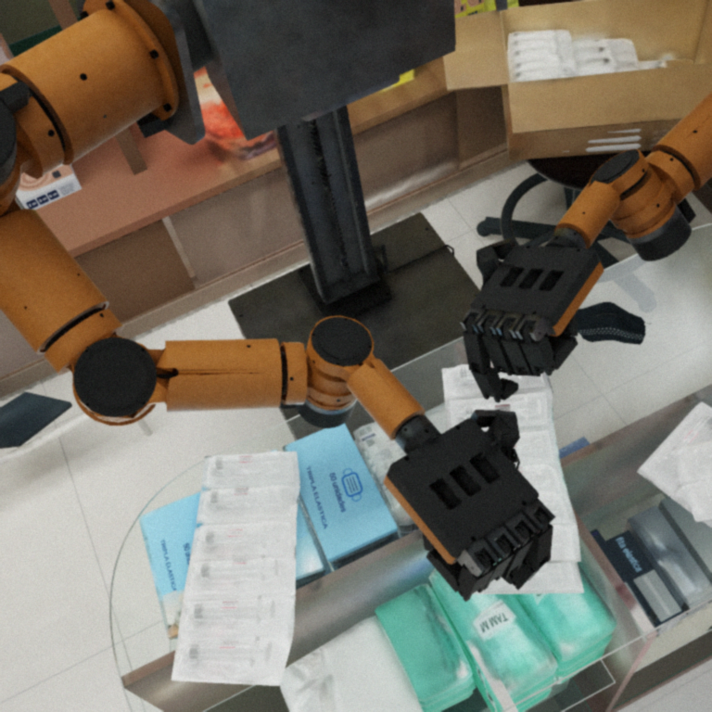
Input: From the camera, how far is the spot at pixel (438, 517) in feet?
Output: 2.8
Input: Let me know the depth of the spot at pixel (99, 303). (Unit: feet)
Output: 3.3
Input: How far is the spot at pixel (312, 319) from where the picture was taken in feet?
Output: 6.4
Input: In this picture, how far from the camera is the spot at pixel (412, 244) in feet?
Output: 6.7
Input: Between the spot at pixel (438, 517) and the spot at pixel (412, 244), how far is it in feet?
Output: 4.1
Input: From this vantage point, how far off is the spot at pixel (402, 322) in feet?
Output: 6.3
